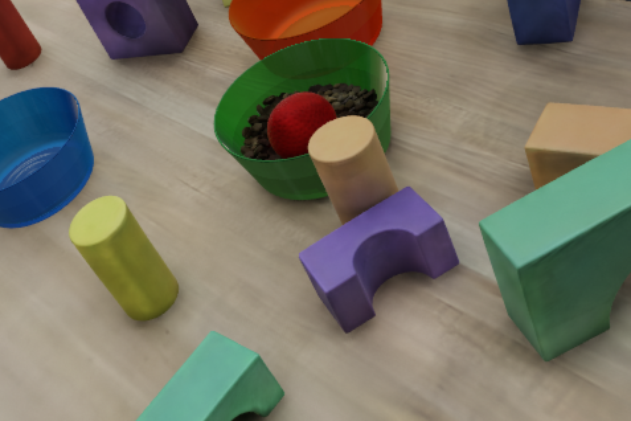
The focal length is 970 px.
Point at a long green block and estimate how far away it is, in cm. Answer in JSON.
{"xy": [558, 268], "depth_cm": 44.3}
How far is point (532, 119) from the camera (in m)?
0.605
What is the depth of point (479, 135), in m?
0.613
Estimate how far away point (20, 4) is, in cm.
99.2
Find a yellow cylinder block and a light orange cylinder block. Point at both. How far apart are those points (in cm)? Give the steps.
Yellow cylinder block: pixel (148, 294), depth: about 59.4 cm
Light orange cylinder block: pixel (348, 187), depth: about 54.0 cm
Gap in the image plane: about 13.3 cm
Depth gap = 59.4 - 54.0 = 5.4 cm
Distance = sqrt(gap in the image plane^2 + depth gap^2) = sqrt(13.3^2 + 5.4^2) = 14.4 cm
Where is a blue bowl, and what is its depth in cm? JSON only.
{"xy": [5, 144], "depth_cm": 77.9}
